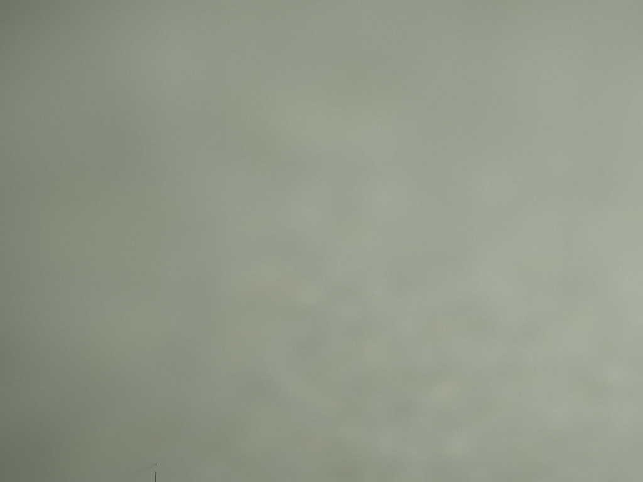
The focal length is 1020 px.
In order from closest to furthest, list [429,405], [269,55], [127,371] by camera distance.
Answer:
[269,55]
[127,371]
[429,405]

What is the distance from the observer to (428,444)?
379.6cm

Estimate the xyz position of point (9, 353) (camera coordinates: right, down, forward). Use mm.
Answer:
(-1029, 369, 3376)

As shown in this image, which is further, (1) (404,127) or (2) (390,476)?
(2) (390,476)

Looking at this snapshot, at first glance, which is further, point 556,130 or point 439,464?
point 439,464

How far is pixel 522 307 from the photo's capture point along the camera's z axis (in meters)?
3.693

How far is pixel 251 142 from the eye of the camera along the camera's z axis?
3314 millimetres

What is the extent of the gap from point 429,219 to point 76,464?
1.487m

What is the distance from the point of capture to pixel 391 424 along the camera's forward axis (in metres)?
3.740

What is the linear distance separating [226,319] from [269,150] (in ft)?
1.974

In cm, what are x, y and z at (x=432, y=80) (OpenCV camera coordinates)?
(36.4, -52.7, 336.5)

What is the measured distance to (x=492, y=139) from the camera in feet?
11.384

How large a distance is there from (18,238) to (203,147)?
25.81 inches

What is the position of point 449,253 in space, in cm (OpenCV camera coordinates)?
(44.5, 4.3, 357.1)

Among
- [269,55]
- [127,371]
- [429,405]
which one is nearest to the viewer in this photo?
[269,55]

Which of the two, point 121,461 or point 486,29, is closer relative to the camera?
point 486,29

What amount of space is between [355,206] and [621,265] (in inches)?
40.65

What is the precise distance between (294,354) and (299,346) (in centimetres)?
3.6

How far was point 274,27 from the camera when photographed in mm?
3213

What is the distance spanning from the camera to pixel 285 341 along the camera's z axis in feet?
11.665

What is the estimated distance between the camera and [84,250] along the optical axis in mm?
3318

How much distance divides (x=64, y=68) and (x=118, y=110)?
20.5cm

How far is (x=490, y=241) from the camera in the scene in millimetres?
3587
